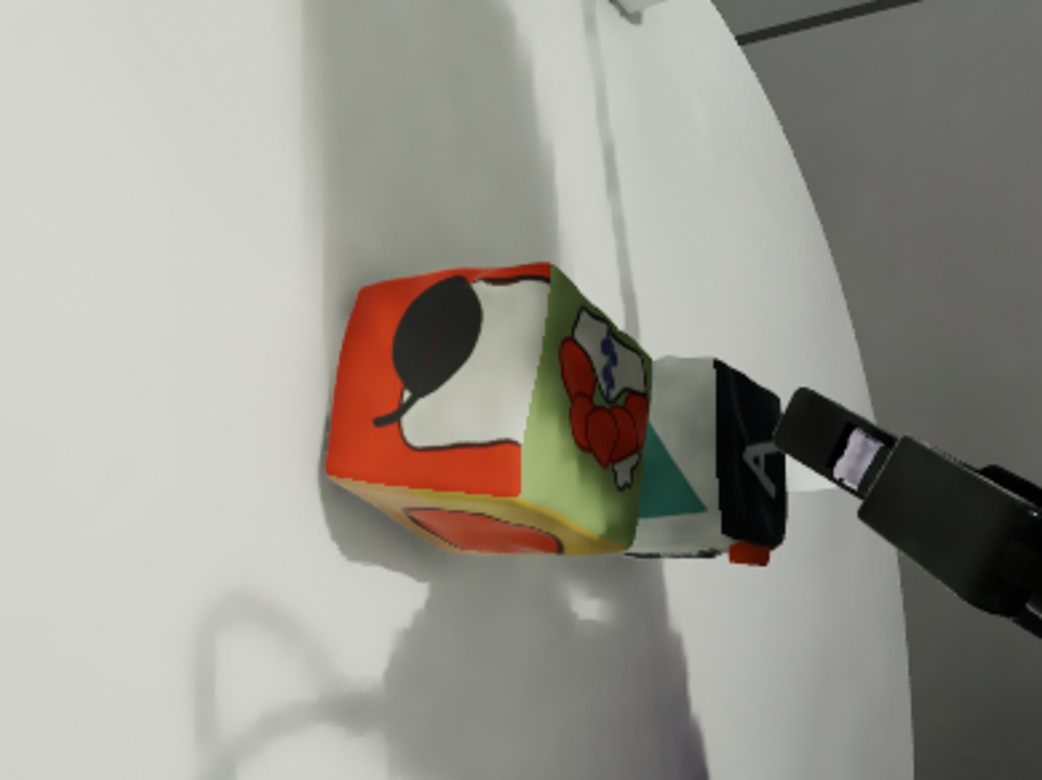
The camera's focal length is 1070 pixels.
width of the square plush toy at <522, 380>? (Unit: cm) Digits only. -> 10.5
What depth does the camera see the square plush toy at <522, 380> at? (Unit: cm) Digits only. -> 31.9
